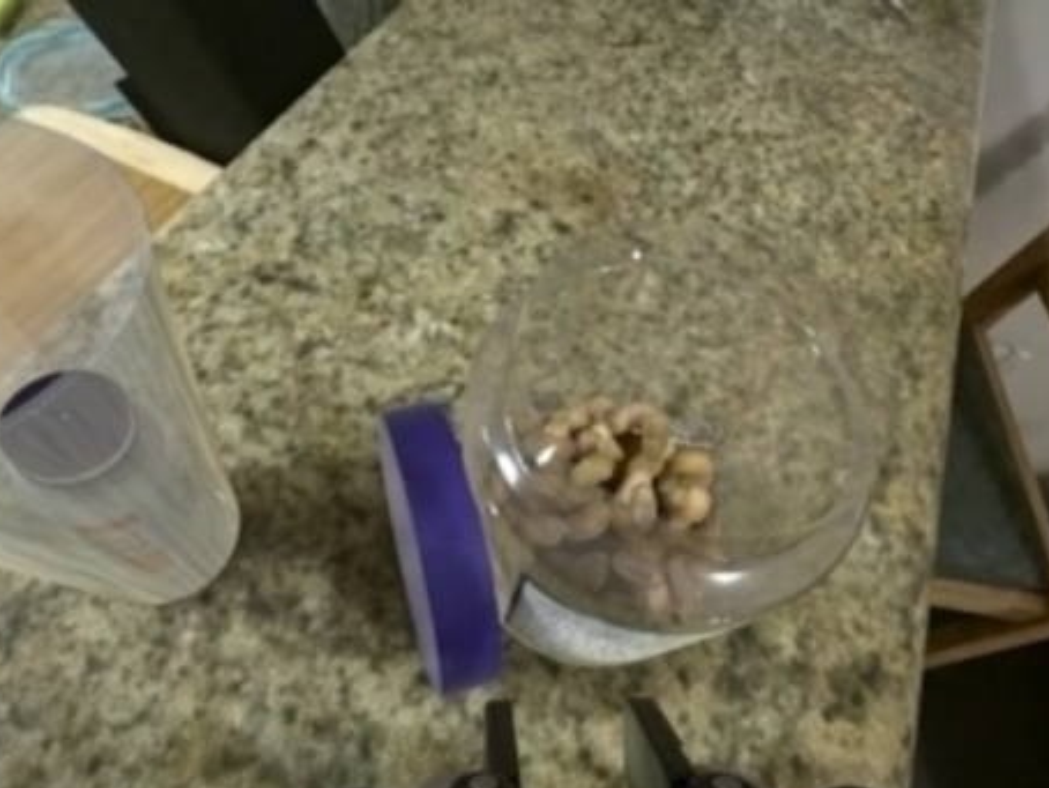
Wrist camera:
<question>Please tell me whether the clear container at (652, 357) or the wooden seat at (987, 481) is farther from the camera. Answer in a sentence.</question>
<answer>Between the clear container at (652, 357) and the wooden seat at (987, 481), the object deeper in the scene is the wooden seat.</answer>
<question>How about the clear container at (652, 357), does it exceed 300 mm across?</question>
<answer>No</answer>
